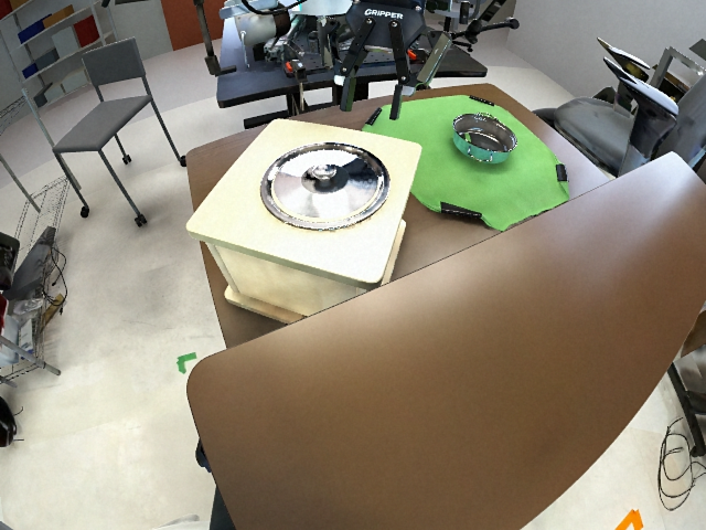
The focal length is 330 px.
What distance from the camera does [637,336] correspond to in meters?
0.16

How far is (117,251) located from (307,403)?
1.51 meters

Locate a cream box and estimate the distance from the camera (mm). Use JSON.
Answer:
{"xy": [291, 264], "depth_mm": 206}

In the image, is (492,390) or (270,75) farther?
(270,75)

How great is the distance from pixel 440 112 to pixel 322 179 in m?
0.38

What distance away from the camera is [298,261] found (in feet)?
0.66

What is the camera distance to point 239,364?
5.86 inches

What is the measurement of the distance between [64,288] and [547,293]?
1720mm

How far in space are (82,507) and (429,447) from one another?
51.13 inches

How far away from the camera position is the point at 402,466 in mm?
125

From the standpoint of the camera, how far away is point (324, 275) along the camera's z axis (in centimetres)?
20.3

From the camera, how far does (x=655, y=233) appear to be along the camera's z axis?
206mm

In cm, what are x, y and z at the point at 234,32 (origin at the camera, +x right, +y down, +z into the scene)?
(-36.2, -70.9, 78.8)

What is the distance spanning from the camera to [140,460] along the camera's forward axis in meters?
0.76

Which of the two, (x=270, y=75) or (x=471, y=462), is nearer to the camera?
(x=471, y=462)

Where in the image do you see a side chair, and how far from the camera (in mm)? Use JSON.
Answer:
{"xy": [109, 63], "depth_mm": 1018}

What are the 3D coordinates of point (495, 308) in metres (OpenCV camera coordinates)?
(0.078, 0.024, 0.168)

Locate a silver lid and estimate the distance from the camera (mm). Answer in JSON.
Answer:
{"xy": [344, 180], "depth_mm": 239}

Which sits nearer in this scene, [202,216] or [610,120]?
[202,216]

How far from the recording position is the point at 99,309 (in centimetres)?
105.9
